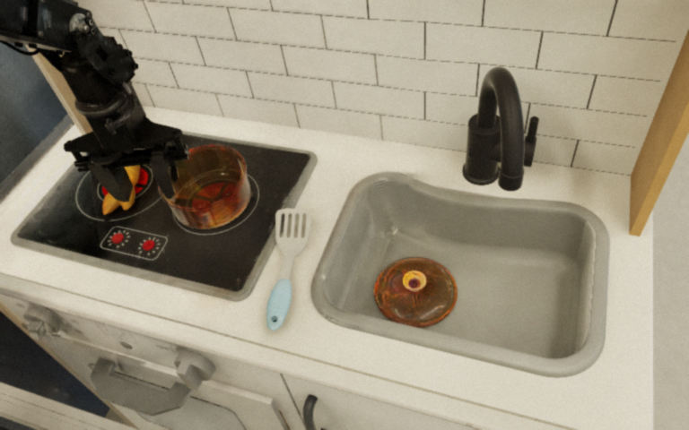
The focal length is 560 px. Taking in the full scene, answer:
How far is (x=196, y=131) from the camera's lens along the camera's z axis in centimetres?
66.5

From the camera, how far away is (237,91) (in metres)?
0.635

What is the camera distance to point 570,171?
21.96 inches

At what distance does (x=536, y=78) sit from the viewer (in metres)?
0.499

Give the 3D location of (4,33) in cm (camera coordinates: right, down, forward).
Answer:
(-21.1, -11.3, 34.7)

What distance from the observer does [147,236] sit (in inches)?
22.00

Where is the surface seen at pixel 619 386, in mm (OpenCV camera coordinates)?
(204, 128, 416)

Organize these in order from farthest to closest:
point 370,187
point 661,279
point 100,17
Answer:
point 661,279, point 100,17, point 370,187

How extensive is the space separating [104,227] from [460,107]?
1.246 feet

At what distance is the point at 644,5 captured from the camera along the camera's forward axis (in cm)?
42.2

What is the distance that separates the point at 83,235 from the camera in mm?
570

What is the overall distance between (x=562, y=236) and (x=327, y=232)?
0.748 feet

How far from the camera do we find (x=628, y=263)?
0.482m

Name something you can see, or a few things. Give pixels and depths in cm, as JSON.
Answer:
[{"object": "amber pot lid", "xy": [403, 299], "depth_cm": 54.7}, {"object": "oven knob", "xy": [190, 366], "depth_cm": 49.6}]

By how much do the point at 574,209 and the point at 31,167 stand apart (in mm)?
596

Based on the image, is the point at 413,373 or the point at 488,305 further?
the point at 488,305

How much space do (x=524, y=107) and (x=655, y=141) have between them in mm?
115

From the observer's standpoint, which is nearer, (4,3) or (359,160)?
(4,3)
